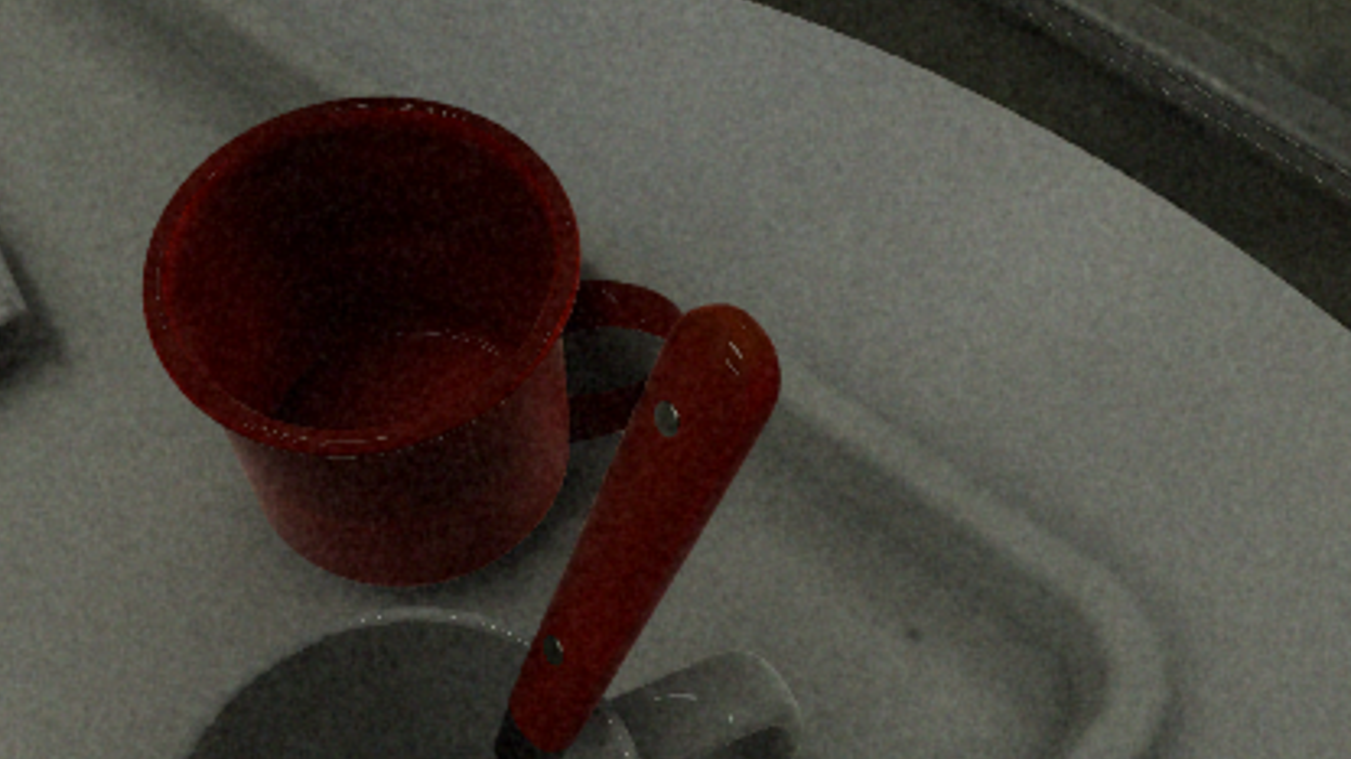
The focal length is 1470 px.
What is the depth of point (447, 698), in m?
0.282
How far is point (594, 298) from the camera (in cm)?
32.3
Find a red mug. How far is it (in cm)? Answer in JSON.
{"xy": [421, 268], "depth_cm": 37.2}
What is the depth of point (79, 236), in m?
0.412
